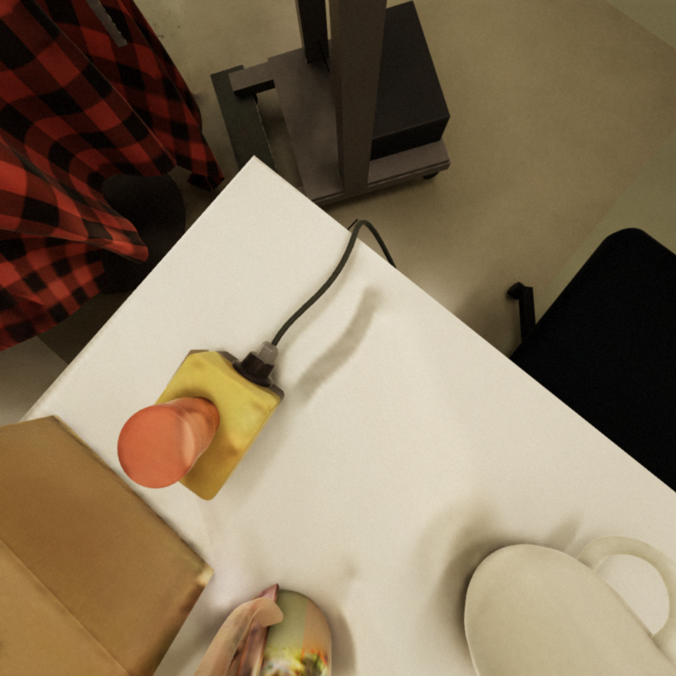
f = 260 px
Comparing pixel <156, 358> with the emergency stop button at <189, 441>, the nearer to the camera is the emergency stop button at <189, 441>.
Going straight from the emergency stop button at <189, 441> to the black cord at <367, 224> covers 208mm.
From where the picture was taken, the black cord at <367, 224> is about 229mm away.
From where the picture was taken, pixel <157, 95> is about 609mm away.
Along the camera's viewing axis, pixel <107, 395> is 231mm out.
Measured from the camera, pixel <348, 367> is 229mm away.
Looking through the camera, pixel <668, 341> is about 496mm away.
